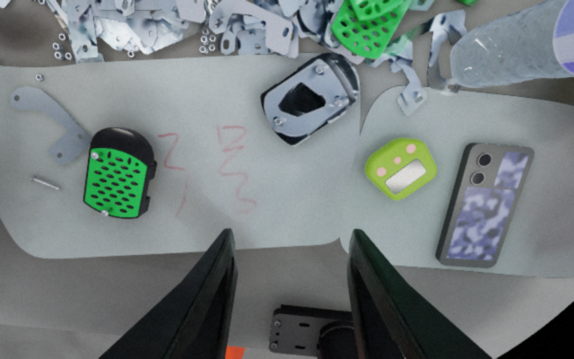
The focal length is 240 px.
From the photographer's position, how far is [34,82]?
26.7 centimetres

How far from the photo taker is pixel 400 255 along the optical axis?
1.090ft

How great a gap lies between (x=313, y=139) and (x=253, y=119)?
0.241 ft

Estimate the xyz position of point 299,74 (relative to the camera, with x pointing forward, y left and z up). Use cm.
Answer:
(24.9, -1.2, 10.6)

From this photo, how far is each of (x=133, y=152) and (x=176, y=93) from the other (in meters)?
0.080

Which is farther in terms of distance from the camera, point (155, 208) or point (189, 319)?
point (155, 208)

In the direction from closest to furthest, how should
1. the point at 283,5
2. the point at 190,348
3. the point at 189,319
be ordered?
the point at 189,319 → the point at 190,348 → the point at 283,5

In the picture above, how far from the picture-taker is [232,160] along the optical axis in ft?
0.967

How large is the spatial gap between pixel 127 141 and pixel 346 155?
247mm

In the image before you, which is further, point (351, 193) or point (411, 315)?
point (351, 193)

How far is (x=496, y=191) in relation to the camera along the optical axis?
297 mm

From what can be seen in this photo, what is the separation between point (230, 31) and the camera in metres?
0.252

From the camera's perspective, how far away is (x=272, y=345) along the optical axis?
34.7cm

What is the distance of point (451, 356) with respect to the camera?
5.5 cm

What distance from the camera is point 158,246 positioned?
1.065 ft

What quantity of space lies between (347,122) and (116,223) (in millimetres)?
317

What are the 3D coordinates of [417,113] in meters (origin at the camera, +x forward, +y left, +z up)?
(0.282, -0.150, 0.076)
